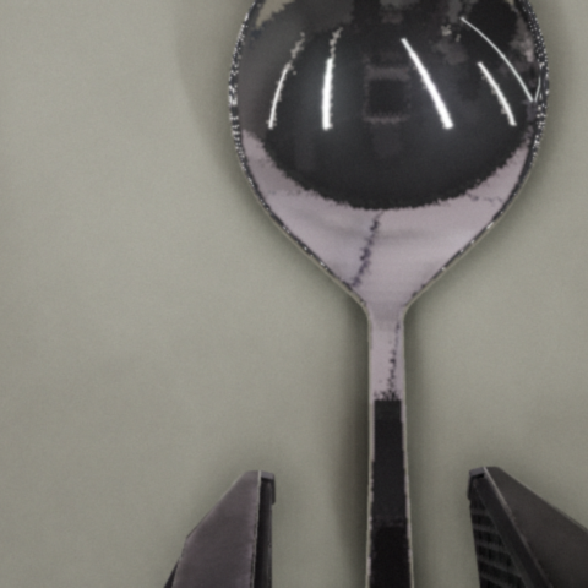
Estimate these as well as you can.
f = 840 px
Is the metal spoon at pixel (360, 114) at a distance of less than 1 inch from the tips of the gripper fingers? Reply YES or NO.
NO.
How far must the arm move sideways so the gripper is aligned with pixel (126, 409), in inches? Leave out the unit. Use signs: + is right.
-1.3
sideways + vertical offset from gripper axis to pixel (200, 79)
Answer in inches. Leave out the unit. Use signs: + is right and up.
(-0.9, 1.3)
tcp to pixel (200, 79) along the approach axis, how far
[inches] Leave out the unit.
2.5
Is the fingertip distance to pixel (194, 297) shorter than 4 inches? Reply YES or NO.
YES.
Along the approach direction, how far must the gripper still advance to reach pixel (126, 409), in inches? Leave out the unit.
1.0
